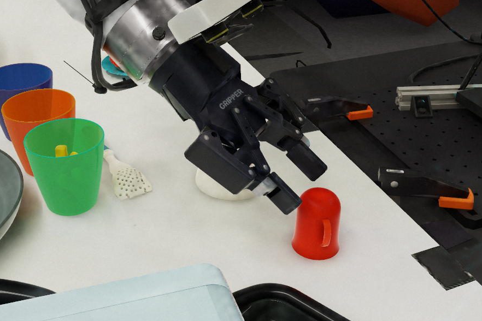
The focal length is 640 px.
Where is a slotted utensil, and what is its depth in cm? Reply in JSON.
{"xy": [114, 166], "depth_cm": 71.3}
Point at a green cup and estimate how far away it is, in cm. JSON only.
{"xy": [77, 189], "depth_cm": 62.5}
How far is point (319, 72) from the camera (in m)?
1.028
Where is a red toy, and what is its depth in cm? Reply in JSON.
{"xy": [323, 238], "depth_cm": 58.3}
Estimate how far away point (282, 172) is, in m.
0.723
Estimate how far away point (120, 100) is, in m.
0.878
